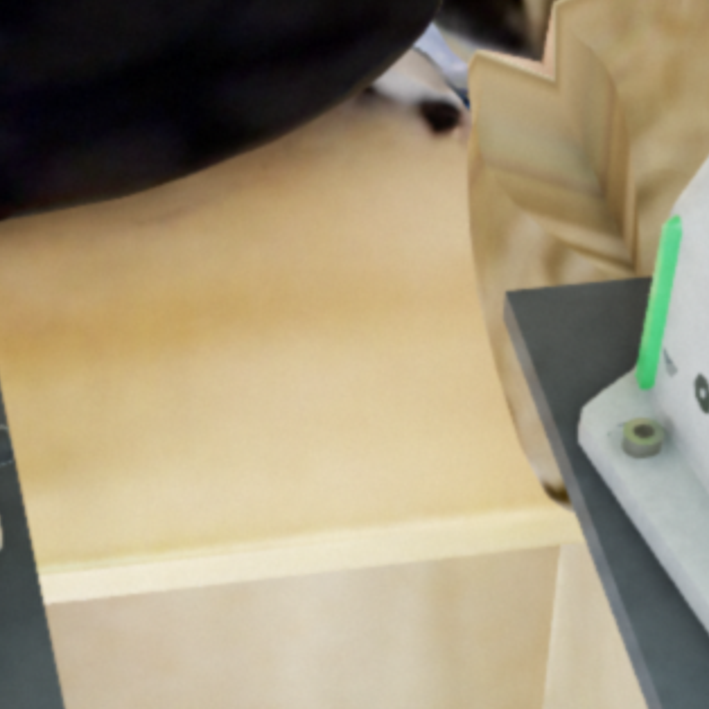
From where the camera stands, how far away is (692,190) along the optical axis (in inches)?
42.42

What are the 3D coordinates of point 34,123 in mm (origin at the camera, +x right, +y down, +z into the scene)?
(-142, -103, 1572)

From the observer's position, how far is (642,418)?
1.110 m

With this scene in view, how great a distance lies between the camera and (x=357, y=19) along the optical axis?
1.587 metres

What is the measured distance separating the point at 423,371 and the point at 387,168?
147 mm

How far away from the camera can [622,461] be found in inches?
43.40

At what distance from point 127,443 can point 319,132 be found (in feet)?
0.789

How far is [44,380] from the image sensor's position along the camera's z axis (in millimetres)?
1553

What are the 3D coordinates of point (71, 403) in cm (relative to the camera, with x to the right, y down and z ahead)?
(-12.3, 2.1, 154.3)

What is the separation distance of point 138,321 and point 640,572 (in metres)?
0.547

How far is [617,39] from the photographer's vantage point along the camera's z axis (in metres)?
1.514

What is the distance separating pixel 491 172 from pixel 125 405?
19.1cm

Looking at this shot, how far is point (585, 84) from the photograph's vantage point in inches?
60.43

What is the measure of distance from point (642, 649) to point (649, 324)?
11.3cm

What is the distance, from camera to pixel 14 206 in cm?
162.3

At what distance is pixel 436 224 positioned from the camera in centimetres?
164.8

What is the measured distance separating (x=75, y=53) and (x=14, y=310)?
0.123 meters

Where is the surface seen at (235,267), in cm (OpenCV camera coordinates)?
(-5.4, -4.0, 161.8)
